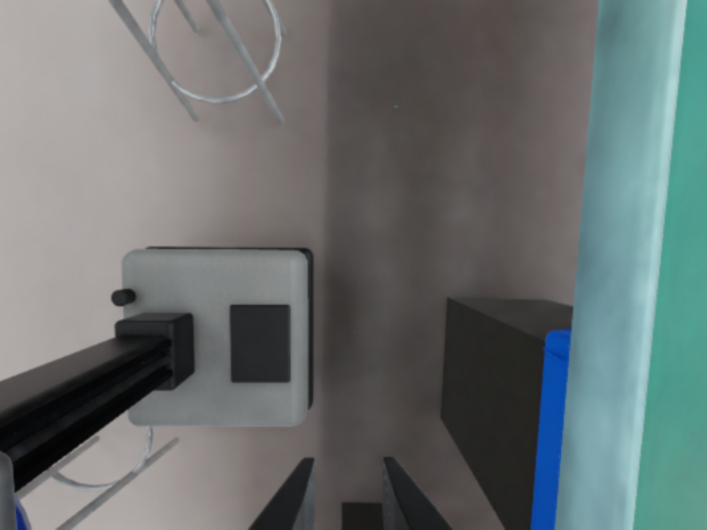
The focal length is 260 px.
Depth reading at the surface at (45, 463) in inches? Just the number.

12.0

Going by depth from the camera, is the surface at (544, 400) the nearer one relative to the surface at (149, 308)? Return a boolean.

true

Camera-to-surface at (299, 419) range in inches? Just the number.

26.0

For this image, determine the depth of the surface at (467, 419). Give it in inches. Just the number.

27.6

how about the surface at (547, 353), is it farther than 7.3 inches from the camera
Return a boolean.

true

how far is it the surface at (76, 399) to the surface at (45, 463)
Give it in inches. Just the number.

2.8

